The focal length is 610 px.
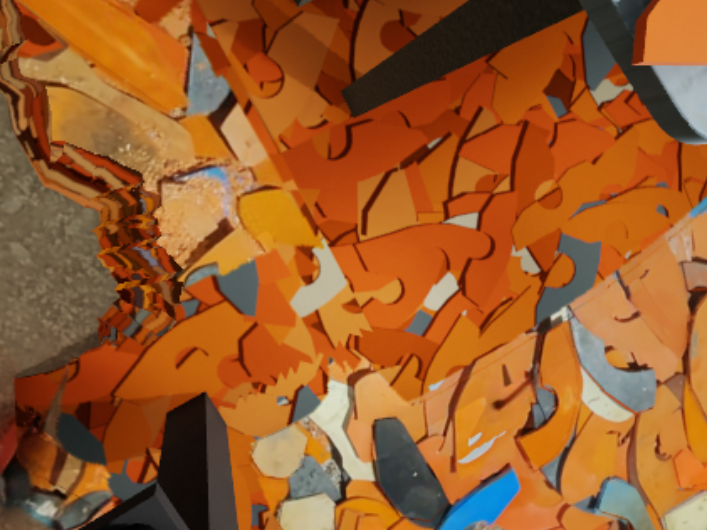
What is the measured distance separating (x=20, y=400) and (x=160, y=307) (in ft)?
0.54

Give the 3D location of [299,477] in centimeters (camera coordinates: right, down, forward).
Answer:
(-6.0, 23.9, 69.0)

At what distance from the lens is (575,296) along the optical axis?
69.6 centimetres

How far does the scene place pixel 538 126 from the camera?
2.135ft

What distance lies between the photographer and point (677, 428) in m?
0.76

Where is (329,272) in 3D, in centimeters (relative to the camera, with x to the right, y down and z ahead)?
(-2.5, 0.8, 64.4)

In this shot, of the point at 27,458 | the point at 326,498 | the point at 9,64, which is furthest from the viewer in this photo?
the point at 326,498

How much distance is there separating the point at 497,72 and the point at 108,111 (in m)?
0.39

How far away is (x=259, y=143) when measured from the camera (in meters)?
0.61

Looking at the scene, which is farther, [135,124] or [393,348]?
[393,348]

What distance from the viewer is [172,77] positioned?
59.1 cm

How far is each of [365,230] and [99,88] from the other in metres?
0.29

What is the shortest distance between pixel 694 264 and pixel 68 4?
2.395ft

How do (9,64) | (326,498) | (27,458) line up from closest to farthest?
1. (9,64)
2. (27,458)
3. (326,498)

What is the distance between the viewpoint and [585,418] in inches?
28.89

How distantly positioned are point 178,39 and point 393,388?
0.43m

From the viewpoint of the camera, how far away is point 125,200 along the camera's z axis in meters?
0.62

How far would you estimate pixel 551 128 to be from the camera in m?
0.65

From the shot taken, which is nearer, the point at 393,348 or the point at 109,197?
the point at 109,197

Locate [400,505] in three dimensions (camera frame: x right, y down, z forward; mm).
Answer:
(56, 286, 721)

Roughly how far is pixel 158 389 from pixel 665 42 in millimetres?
585

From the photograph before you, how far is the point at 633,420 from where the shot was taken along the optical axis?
2.443 feet

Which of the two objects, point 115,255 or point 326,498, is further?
point 326,498
